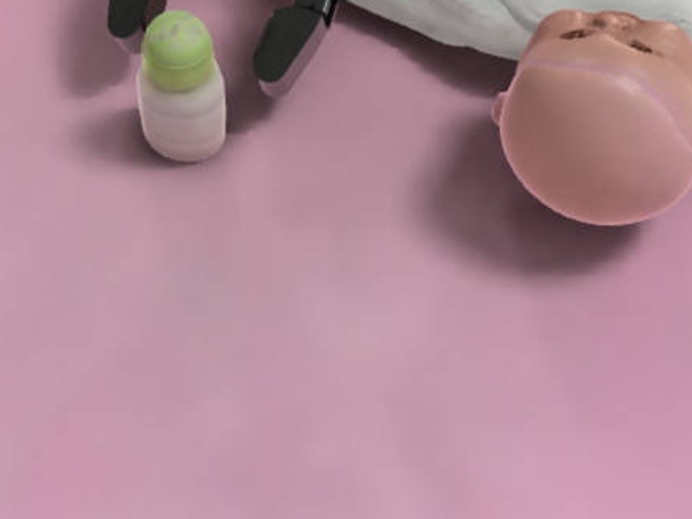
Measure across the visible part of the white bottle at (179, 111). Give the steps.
Real span ≈ 5.3 cm
Edge pixels: (139, 113), (225, 110)
Span in the image = √((225 - 139)² + (113 - 110)²) = 86 px
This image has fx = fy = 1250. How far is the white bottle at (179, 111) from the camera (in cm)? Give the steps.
Depth = focal length · real span / span in the image = 1250 · 5.3 / 86 = 77.0 cm
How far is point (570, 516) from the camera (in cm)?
64.1
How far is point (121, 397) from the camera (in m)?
0.69
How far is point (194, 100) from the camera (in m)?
0.74
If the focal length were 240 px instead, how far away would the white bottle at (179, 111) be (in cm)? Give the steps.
Depth = focal length · real span / span in the image = 240 · 5.3 / 86 = 14.8 cm
